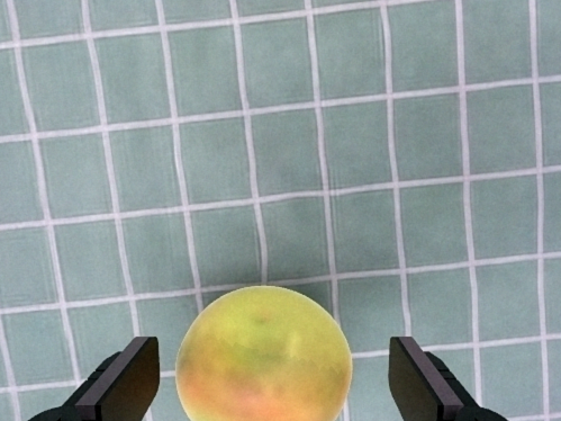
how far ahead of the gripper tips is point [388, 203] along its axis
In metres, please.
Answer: 0.057m
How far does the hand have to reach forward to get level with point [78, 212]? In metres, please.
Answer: 0.058m
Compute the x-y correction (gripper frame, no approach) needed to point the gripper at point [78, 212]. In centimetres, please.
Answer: left: 10.9cm; up: 4.6cm
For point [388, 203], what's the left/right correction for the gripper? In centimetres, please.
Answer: right: 6.0cm
